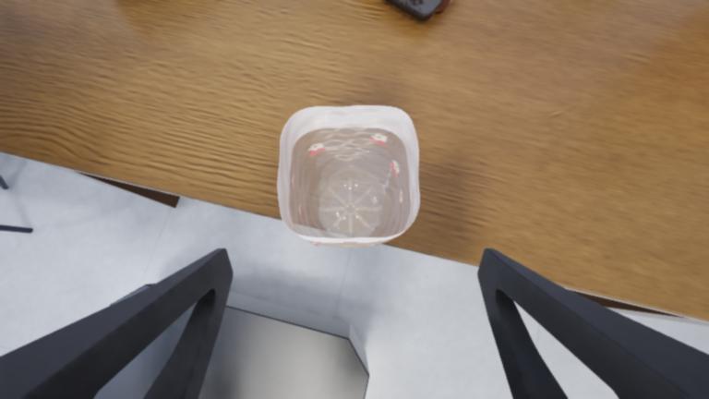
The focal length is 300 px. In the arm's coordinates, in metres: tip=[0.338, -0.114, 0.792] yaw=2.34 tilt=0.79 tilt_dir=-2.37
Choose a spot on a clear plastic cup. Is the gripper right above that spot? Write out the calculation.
Clear plastic cup: pixel (359, 185)
Where the gripper would land: (353, 271)
Gap right in the image ≈ 0.004 m
Gap up in the image ≈ 0.062 m
Image right, in the arm's axes = (cos(yaw), sin(yaw)) = (cos(2.34), sin(2.34)) = (-0.696, 0.718)
Image up, in the arm's axes = (-sin(yaw), cos(yaw)) = (-0.718, -0.696)
Move = gap right * image right + gap up * image up = 0.004 * (-0.696, 0.718) + 0.062 * (-0.718, -0.696) = (-0.047, -0.040) m
New position = tip + move = (0.338, -0.114) + (-0.047, -0.040) = (0.291, -0.154) m
Length of the move = sqrt((-0.047)^2 + (-0.040)^2) = 0.062 m
Lined up (within 0.02 m)? 0.062 >= 0.02, so no
